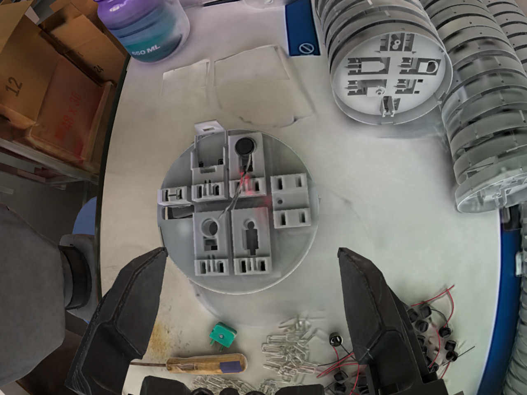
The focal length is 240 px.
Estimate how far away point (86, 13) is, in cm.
76.4
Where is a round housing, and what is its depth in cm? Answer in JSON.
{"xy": [282, 228], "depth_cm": 14.1}
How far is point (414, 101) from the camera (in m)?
0.19
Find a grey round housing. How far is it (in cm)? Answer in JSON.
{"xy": [362, 58], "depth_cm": 15.8}
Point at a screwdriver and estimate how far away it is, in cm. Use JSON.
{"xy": [228, 362], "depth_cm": 17.8}
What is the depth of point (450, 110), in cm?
15.7
